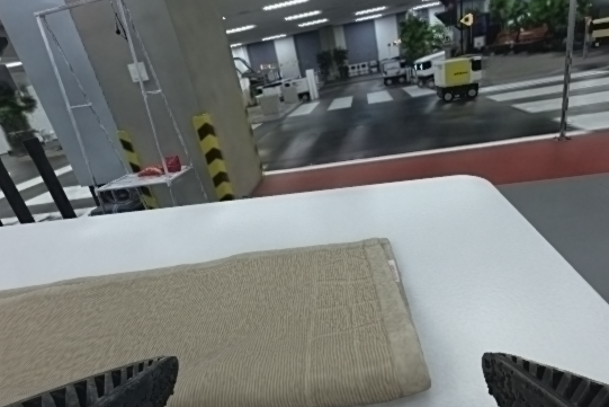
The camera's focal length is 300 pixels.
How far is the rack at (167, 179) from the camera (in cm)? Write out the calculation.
Actual span ~ 60.3 cm
Edges: (73, 127), (163, 90)
Span in pixels = sqrt((163 - 73)**2 + (127 - 90)**2) = 97 px
Depth = focal length * actual span / span in pixels = 300 * 60.3 / 97 = 186.5 cm
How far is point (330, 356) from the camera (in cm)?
18.1
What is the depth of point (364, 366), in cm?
17.1
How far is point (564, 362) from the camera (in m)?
0.180
